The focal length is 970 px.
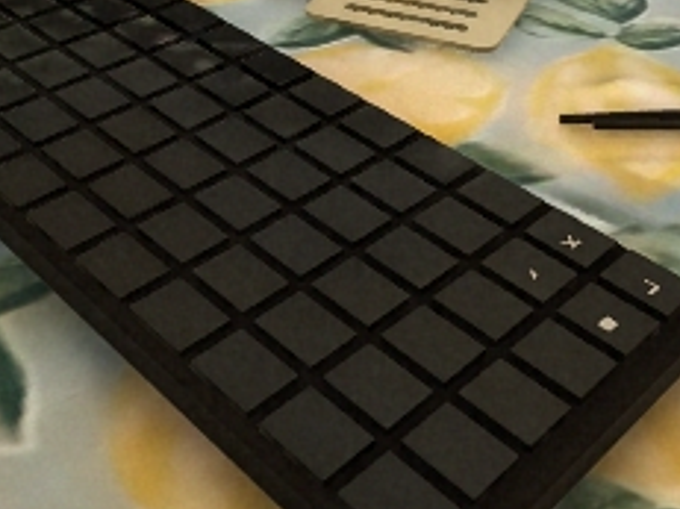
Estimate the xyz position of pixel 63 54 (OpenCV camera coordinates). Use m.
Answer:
(-0.088, -0.064, 0.314)

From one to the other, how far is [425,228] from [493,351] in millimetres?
43

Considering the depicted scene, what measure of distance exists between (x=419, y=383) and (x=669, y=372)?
5.9cm

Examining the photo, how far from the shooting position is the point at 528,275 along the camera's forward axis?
23.3 cm

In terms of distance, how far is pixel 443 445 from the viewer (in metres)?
0.195

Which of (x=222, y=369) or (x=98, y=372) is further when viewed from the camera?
(x=98, y=372)

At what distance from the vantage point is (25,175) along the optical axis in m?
0.265

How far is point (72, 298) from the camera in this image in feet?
0.799

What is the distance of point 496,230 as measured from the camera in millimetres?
246

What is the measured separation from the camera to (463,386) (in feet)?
0.689

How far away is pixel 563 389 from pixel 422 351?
0.031 m

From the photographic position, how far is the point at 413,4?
37.6 centimetres

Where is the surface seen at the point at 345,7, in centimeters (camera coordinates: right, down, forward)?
(0.3, -9.6, 37.2)

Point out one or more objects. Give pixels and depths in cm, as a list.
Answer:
- black keyboard (398, 428): 20.2 cm
- slotted turner (493, 10): 36.9 cm

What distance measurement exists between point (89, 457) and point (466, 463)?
0.082 metres

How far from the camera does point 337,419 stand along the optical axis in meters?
0.201
